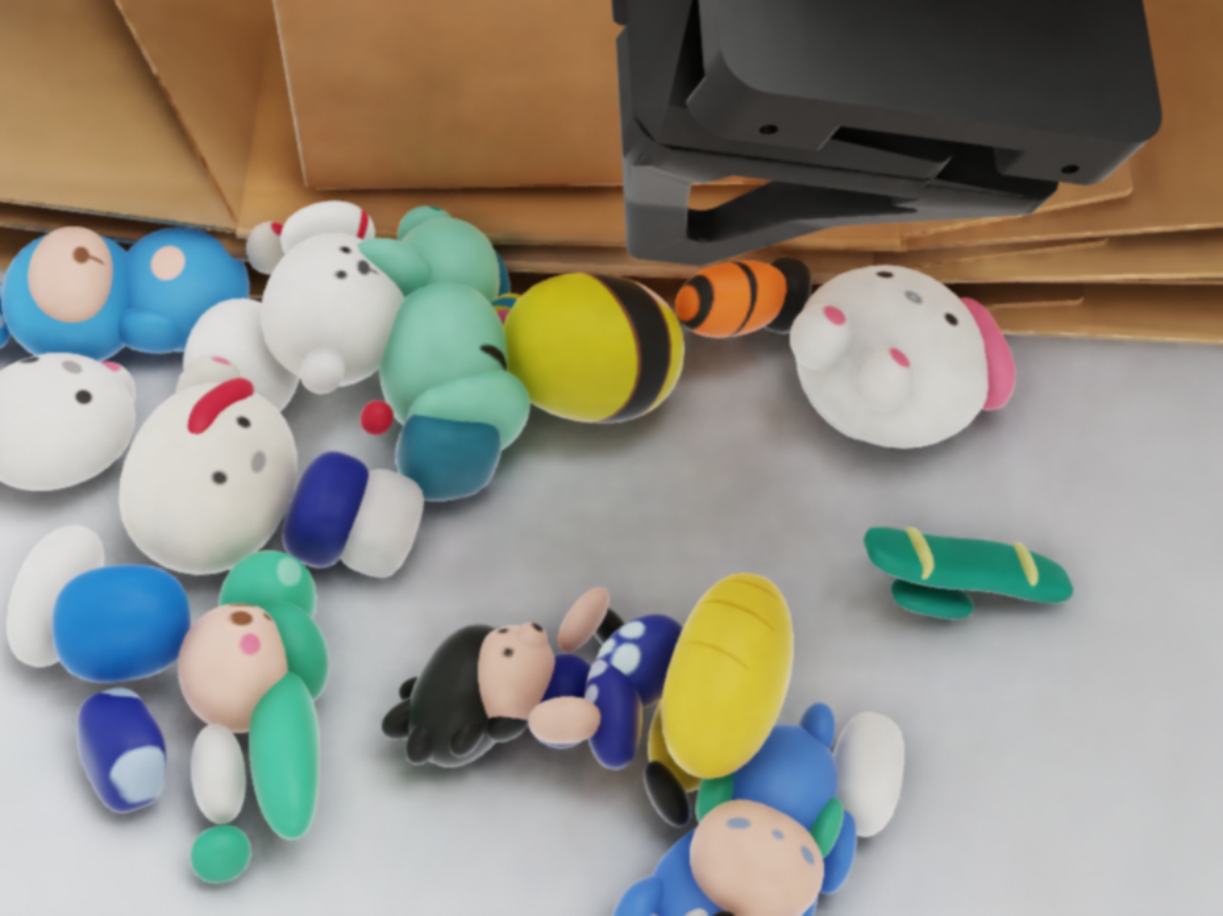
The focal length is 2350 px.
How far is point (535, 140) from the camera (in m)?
0.53
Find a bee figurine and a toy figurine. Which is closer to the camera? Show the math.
Bee figurine: pixel (618, 333), depth ≈ 49.8 cm
Toy figurine: pixel (462, 707), depth ≈ 44.3 cm
Depths: 44.3 < 49.8
Closer to the camera: toy figurine
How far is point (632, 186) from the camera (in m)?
0.35
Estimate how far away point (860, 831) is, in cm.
44.1
